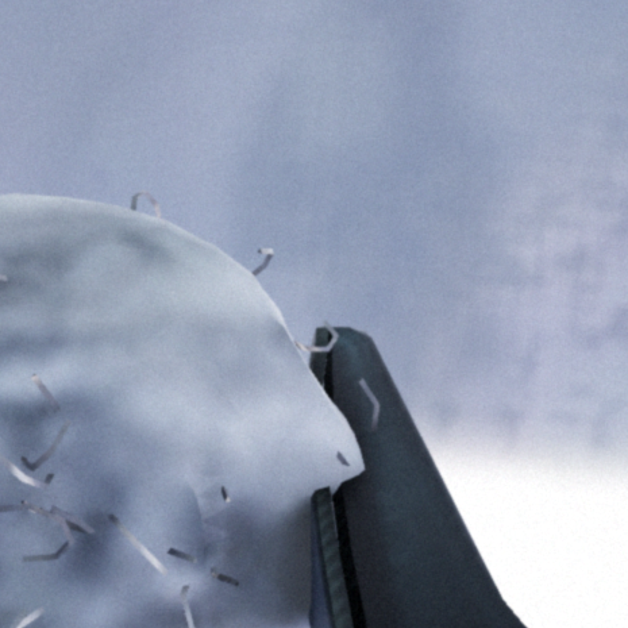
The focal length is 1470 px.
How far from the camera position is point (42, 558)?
0.273ft

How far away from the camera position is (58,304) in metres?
0.086

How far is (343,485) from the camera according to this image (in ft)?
0.299

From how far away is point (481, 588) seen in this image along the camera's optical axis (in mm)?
82

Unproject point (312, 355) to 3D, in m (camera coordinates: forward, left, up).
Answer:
(0.107, 0.000, -0.003)

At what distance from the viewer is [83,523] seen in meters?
0.080

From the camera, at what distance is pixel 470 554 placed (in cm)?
8.5

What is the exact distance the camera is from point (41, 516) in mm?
84

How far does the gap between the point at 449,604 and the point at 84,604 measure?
21 mm

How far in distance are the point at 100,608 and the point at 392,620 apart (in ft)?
0.055

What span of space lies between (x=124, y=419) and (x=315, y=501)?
0.043 ft

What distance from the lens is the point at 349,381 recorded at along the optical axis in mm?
103

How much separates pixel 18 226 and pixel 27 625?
0.084ft

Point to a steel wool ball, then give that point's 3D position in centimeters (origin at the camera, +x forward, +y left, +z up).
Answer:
(96, 473), at (8.4, 1.2, -0.9)

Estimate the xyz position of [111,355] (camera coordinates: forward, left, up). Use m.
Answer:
(0.084, 0.012, -0.002)
